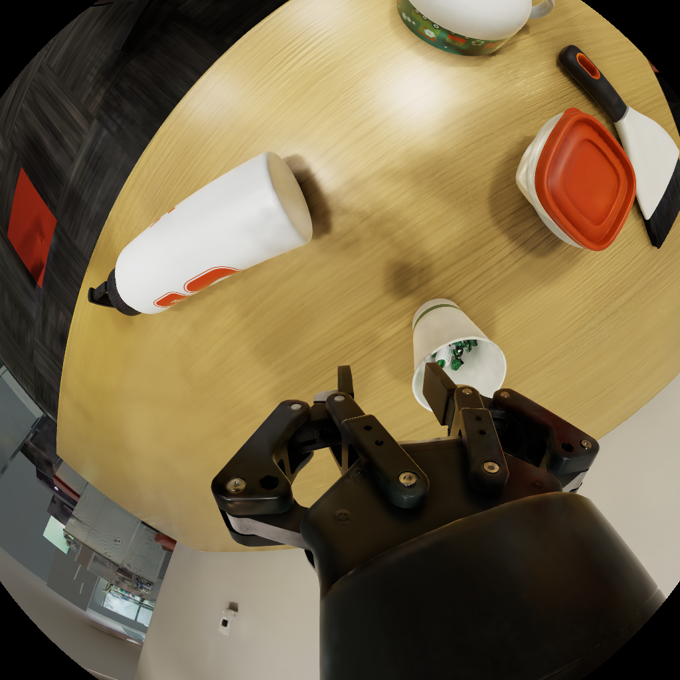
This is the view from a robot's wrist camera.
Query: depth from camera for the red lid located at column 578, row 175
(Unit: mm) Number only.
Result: 154
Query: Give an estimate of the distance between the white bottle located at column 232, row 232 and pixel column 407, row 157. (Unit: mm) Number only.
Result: 180
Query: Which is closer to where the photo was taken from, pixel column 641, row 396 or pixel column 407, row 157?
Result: pixel column 407, row 157
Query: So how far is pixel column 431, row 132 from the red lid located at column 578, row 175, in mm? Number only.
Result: 144
